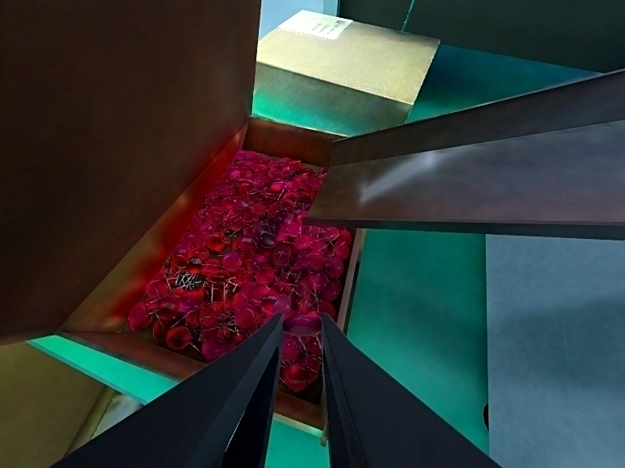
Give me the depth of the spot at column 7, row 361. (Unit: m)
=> Around 0.220 meters
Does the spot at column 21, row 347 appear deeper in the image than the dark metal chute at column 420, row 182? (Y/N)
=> Y
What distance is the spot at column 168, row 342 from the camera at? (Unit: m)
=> Around 0.165 meters
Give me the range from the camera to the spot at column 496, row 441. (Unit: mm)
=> Around 134 millimeters
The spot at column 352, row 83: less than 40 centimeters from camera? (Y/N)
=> Y
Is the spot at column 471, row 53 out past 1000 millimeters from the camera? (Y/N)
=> N
